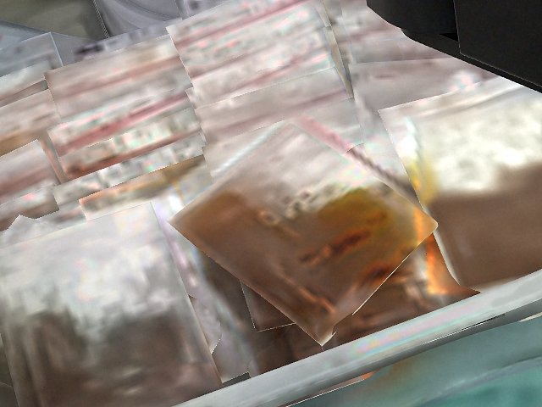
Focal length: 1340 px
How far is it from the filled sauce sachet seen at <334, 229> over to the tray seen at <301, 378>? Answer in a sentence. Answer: The filled sauce sachet seen at <334, 229> and the tray seen at <301, 378> are 2.8 inches apart.
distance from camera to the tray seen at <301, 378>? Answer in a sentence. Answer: Along the camera's viewing axis, the tray seen at <301, 378> is 20.5 inches out.
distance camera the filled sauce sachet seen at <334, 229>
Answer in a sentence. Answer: The picture puts the filled sauce sachet seen at <334, 229> at a depth of 22.2 inches.
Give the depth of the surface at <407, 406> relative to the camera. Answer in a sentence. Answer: From the lens, the surface at <407, 406> is about 22.3 inches away.
